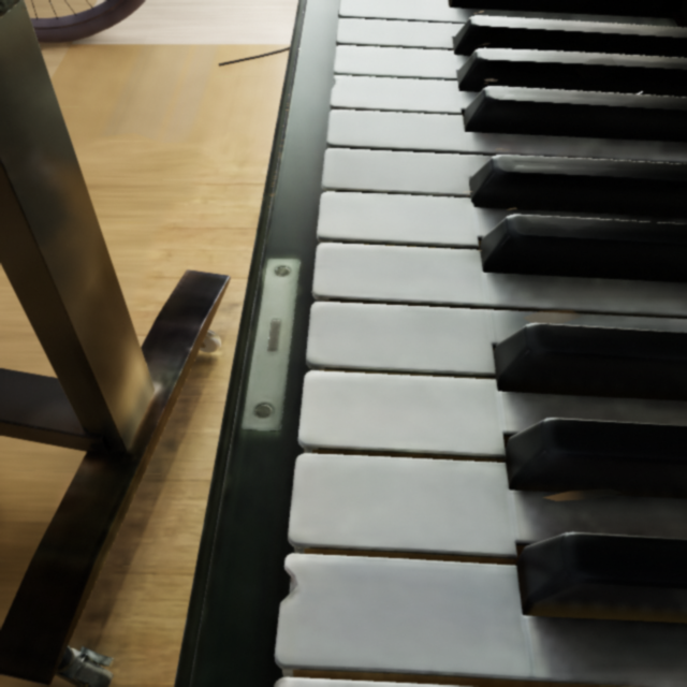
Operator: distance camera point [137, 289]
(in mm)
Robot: roughly 1255 mm
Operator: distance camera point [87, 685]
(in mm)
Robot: roughly 800 mm
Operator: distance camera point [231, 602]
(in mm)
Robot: roughly 158 mm
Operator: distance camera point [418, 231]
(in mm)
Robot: roughly 208 mm
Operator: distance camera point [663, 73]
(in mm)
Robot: roughly 254 mm
